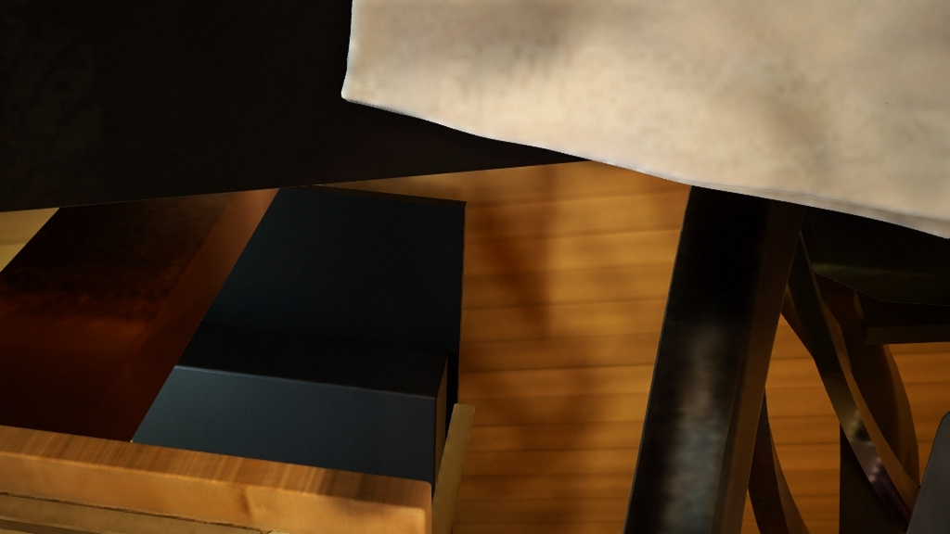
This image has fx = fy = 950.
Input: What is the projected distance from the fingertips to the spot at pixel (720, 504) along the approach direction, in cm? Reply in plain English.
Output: Measured along the approach axis, the fingertips are short of the spot at pixel (720, 504) by 14.2 centimetres.
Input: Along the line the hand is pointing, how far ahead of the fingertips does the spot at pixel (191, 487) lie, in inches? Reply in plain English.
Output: Along where the gripper points, the separation between its tips and the spot at pixel (191, 487) is 11.5 inches.
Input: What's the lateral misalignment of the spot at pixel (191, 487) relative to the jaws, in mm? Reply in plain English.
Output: Measured left/right from the fingertips, the spot at pixel (191, 487) sits 139 millimetres left.
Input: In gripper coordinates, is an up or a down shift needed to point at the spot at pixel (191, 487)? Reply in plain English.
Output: To aim directly at the spot at pixel (191, 487), the end effector must shift, in its own frame, down.
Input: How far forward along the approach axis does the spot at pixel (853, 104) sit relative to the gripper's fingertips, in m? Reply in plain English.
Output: Only counting the approach direction, the spot at pixel (853, 104) is forward of the fingertip plane by 0.210 metres.
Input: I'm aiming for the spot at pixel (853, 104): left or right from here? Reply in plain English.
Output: Measured against the claw, the spot at pixel (853, 104) lies right.
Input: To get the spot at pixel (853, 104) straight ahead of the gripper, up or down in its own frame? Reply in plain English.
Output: In the tool frame, the vertical direction toward the spot at pixel (853, 104) is down.
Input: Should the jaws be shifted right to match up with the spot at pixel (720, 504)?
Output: yes
